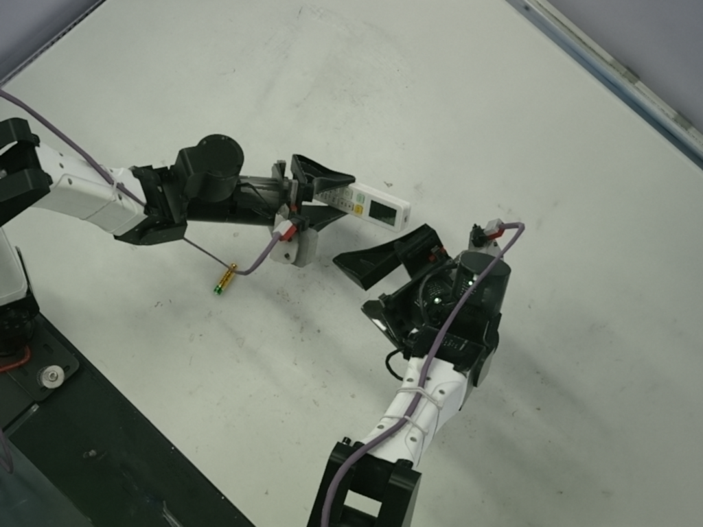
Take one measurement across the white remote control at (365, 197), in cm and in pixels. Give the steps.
Actual span ≈ 3.9 cm
Edge pixels: (358, 217), (370, 186)
Span in pixels = sqrt((370 - 358)^2 + (217 - 186)^2) = 33 px
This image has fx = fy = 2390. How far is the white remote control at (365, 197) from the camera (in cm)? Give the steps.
Depth = focal length * actual span / span in pixels = 2390 * 3.9 / 33 = 282.5 cm
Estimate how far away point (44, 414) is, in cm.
287.0
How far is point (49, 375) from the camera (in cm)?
286.8
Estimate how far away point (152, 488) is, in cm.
282.5
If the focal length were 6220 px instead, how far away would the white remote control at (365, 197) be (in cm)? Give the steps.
Depth = focal length * actual span / span in pixels = 6220 * 3.9 / 33 = 735.1 cm
